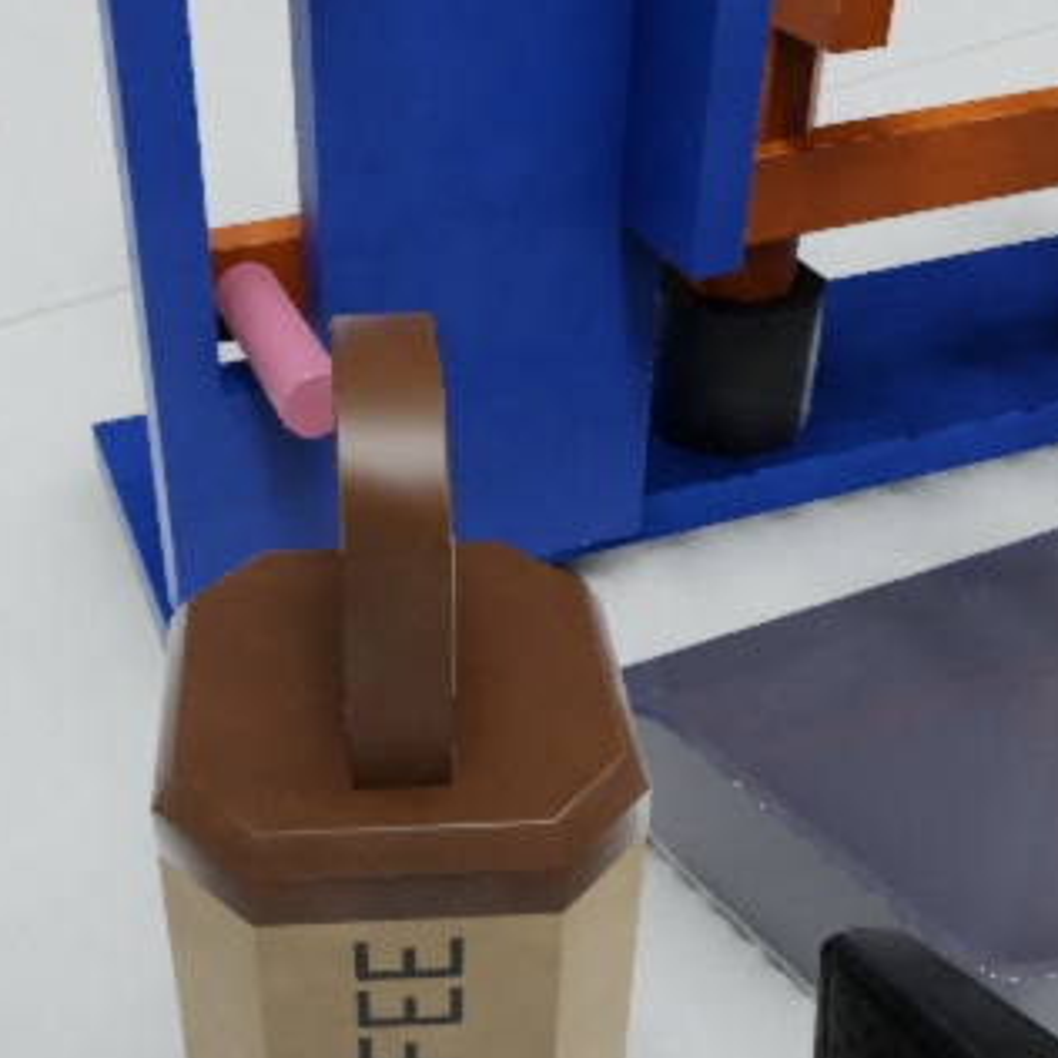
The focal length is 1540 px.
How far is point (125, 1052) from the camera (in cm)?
19.5
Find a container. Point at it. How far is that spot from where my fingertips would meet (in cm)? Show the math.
Where the fingertips would meet: at (371, 1057), depth ≈ 11.5 cm
Container: at (366, 959), depth ≈ 12.1 cm
Ahead = object depth − fingertip depth = 12.1 − 11.5 = 0.6 cm
Right of the fingertips ≈ 0.0 cm
Down from the fingertips ≈ -0.5 cm
Straight-line distance = √(ahead² + right² + down²) = √(0.6² + 0.0² + (-0.5)²) = 0.8 cm
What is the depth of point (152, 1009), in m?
0.201
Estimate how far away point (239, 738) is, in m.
0.125
